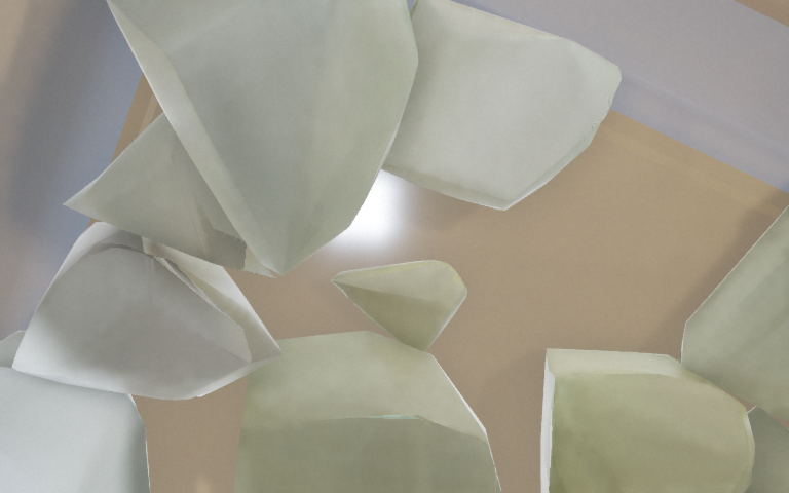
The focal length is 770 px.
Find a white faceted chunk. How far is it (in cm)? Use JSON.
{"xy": [115, 341], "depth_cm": 10.4}
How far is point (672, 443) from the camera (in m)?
0.104
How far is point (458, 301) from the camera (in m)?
0.114
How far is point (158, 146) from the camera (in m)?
0.109
